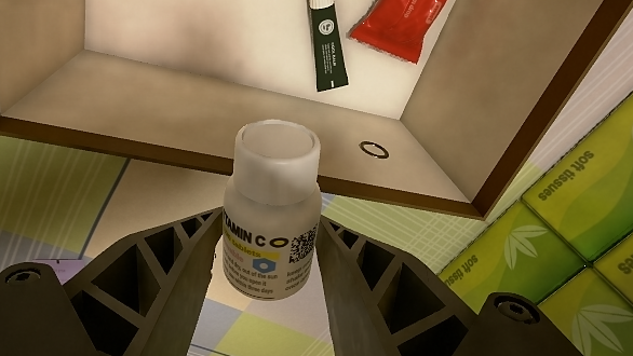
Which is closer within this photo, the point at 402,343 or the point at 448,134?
the point at 402,343

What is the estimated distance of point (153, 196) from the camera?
1.002 ft

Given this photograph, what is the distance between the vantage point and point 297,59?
260mm

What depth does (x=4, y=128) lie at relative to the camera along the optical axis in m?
0.14

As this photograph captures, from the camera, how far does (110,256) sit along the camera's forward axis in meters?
0.07

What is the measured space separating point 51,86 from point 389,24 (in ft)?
0.66

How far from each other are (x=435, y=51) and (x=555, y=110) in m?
0.11

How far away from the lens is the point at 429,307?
78 mm

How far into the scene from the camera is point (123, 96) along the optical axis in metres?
0.19

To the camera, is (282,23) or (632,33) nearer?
(282,23)

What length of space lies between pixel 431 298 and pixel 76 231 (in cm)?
33.0

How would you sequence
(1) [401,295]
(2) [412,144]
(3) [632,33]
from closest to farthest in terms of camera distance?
(1) [401,295] → (2) [412,144] → (3) [632,33]

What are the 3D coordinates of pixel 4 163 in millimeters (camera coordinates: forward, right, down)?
(262, -242, -11)

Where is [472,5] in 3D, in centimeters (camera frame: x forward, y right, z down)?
(24.2, 9.7, -11.1)

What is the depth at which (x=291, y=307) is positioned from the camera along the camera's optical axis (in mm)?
417

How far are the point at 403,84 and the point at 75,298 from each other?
0.27 m

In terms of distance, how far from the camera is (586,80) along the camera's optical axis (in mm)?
319
